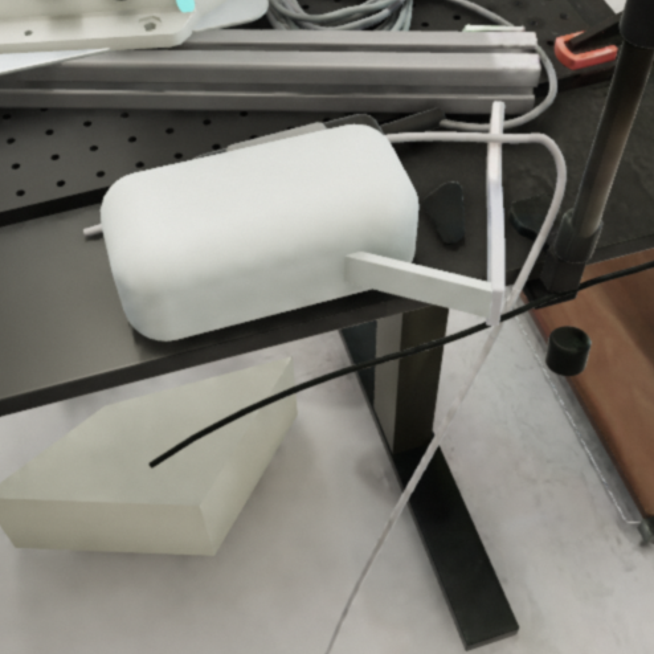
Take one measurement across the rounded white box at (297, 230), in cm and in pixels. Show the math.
Physical size ≈ 21.2 cm
Opposite edges: (104, 240), (504, 221)
Size in pixels = √((504 − 104)² + (240 − 221)²) = 400 px
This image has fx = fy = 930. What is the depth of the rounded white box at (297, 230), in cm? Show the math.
Depth = focal length × physical size ÷ size in pixels = 930 × 21.2 ÷ 400 = 49.3 cm
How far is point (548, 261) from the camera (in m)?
0.552
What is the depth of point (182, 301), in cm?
48.7
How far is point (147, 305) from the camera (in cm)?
48.5
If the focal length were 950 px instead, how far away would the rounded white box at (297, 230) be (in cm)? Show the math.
Depth = focal length × physical size ÷ size in pixels = 950 × 21.2 ÷ 400 = 50.4 cm
